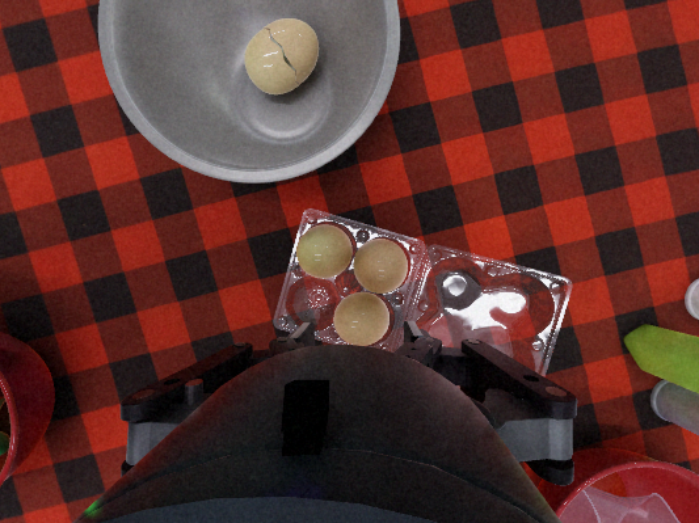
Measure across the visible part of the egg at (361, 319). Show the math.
Physical size ≈ 4.4 cm
Edge pixels: (333, 319), (389, 319)
Apparent size = 389 − 333 = 56 px
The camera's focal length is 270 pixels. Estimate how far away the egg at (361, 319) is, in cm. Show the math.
Depth = focal length × physical size ÷ apparent size = 270 × 4.4 ÷ 56 = 21.2 cm
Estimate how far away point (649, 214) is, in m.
0.264
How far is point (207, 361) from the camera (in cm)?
11.3
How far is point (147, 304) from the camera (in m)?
0.259
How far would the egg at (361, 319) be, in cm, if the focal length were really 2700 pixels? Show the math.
Depth = focal length × physical size ÷ apparent size = 2700 × 4.4 ÷ 56 = 212.1 cm
